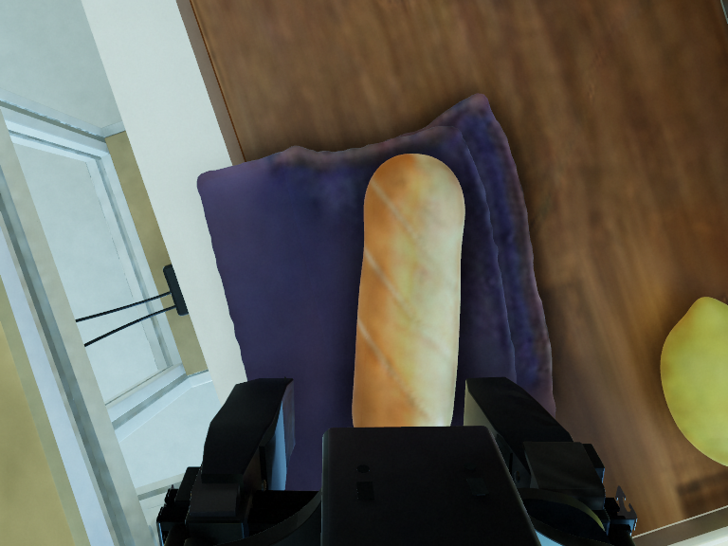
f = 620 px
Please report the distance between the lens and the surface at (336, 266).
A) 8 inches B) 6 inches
A) 8 inches
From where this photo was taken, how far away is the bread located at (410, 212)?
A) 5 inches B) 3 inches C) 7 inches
C) 7 inches
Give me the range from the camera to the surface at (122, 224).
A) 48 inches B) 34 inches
B) 34 inches
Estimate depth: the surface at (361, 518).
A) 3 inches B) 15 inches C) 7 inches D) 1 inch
A) 3 inches
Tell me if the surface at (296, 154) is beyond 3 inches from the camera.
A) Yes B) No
A) Yes
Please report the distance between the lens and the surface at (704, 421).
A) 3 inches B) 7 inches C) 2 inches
B) 7 inches
